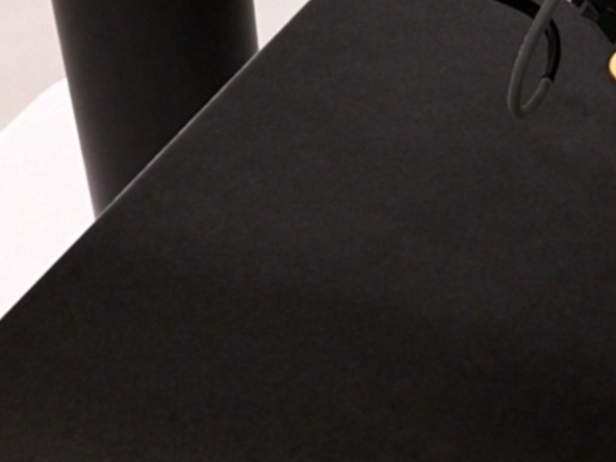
Which is closer to where the photo was taken from, the spot at column 227, row 43 or the spot at column 7, row 383?
Options: the spot at column 227, row 43 | the spot at column 7, row 383
Answer: the spot at column 7, row 383
The spot at column 198, row 138 or the spot at column 601, row 312, which one's closer?
Options: the spot at column 198, row 138 | the spot at column 601, row 312
Answer: the spot at column 601, row 312
depth of the spot at column 159, row 267
Options: 610 mm | 327 mm
Answer: 610 mm
Distance from the spot at column 159, row 267 to the spot at column 546, row 136?
Options: 53 mm | 91 mm | 154 mm
Answer: 154 mm
Looking at this photo, what's the depth of the spot at column 529, row 140?
Options: 1064 mm | 640 mm
Answer: 640 mm
